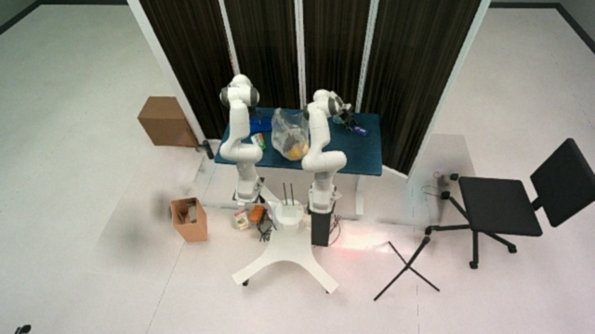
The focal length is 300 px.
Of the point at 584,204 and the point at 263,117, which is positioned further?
the point at 263,117

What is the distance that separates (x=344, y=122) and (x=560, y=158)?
139.9 centimetres

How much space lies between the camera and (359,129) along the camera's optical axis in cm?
230.5

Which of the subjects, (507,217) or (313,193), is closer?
(313,193)

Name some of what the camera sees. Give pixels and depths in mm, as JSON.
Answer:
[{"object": "clear plastic bag", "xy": [282, 136], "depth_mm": 2023}, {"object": "light stand", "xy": [420, 249], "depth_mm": 1876}, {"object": "open carton", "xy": [178, 213], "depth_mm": 2569}, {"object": "office chair", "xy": [498, 214], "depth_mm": 2104}]

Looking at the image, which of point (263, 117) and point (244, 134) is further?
point (263, 117)

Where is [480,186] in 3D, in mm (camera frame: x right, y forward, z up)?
(1376, 2254, -144)

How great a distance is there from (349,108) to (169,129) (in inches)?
75.08

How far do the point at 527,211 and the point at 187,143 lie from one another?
3.08 m

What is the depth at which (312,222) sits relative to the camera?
219.4 centimetres

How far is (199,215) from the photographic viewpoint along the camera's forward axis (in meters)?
2.46

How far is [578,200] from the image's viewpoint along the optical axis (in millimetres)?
1758

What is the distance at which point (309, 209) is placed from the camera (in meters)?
1.91

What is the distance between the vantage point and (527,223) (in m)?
2.06

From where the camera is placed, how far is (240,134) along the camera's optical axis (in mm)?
1686

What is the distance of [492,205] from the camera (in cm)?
215.0

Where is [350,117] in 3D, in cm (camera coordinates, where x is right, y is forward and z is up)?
(40.0, 227.7, 37.9)

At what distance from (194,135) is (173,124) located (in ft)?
0.84
